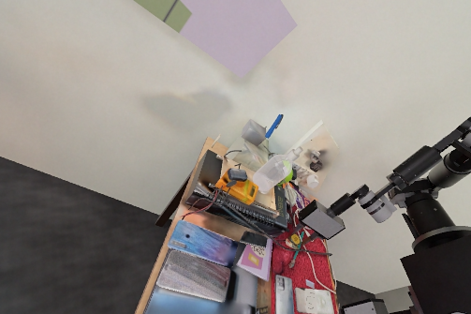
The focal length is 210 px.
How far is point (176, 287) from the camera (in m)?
0.461
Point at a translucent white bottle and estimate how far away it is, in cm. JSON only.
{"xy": [275, 171], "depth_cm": 65.0}
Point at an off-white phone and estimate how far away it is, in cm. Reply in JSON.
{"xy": [318, 306], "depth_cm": 70.1}
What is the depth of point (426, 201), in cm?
80.4
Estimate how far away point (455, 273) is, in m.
0.622
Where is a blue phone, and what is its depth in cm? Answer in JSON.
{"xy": [195, 237], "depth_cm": 55.3}
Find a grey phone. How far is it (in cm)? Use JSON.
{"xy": [205, 284], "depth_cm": 50.1}
